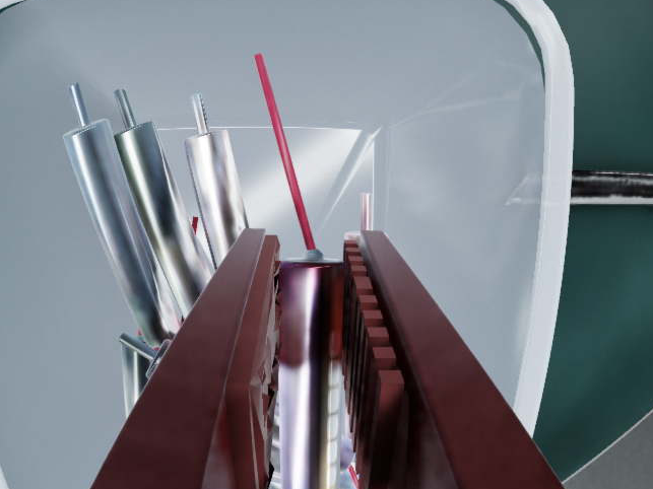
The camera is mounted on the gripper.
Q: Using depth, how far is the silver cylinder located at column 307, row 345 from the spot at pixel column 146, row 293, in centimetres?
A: About 5.5 cm
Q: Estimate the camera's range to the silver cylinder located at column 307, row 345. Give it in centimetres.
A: About 7.0 cm
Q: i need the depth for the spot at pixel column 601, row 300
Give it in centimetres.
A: About 13.2 cm
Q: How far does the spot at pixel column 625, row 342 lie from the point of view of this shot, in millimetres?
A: About 135 mm
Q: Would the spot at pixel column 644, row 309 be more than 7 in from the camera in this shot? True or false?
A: False
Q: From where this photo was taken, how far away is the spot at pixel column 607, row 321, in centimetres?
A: About 13.3 cm
